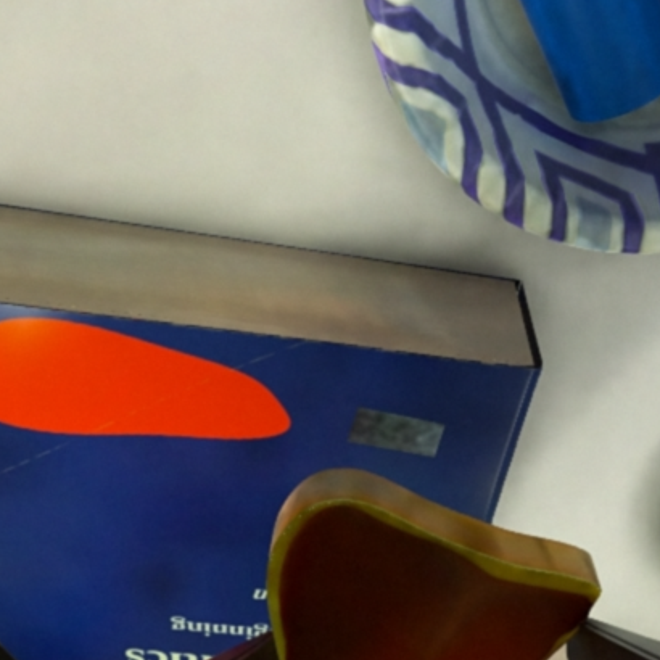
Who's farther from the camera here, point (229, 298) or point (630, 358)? Checking point (229, 298) against point (630, 358), the farther from the camera turns out to be point (630, 358).
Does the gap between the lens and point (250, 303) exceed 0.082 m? yes
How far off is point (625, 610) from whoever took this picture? The image puts point (625, 610) at a depth of 0.309 m.
